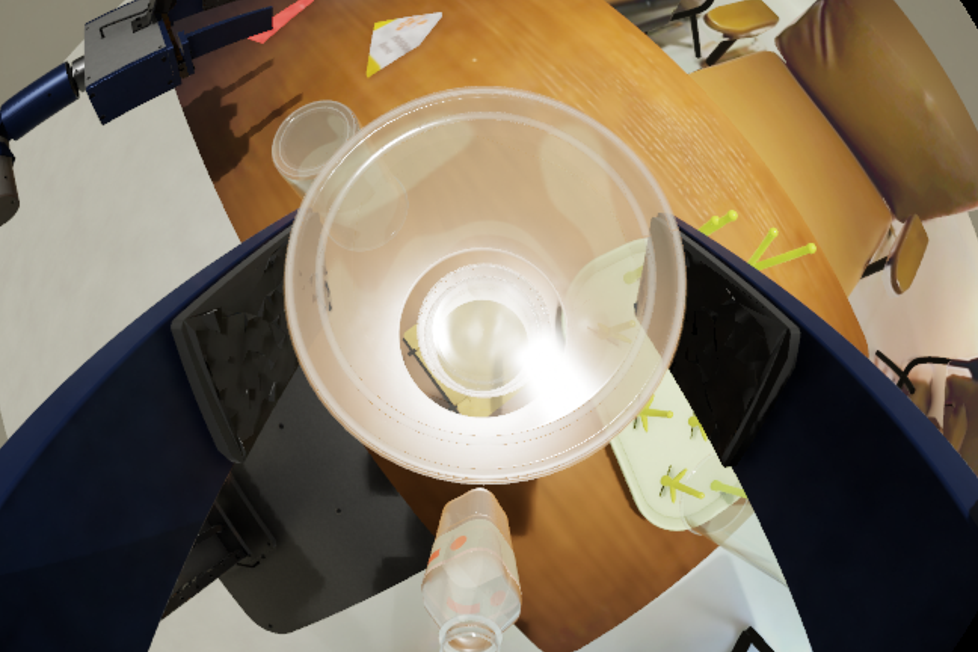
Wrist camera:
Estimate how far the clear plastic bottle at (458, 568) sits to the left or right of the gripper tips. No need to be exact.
Approximately 1 cm left.
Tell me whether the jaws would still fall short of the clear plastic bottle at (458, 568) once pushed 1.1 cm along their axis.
yes
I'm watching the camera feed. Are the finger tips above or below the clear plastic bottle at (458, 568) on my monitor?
The finger tips appear above the clear plastic bottle at (458, 568) in the photo.
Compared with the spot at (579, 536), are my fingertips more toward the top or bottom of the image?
The fingertips are nearer the top of the image than the spot at (579, 536).
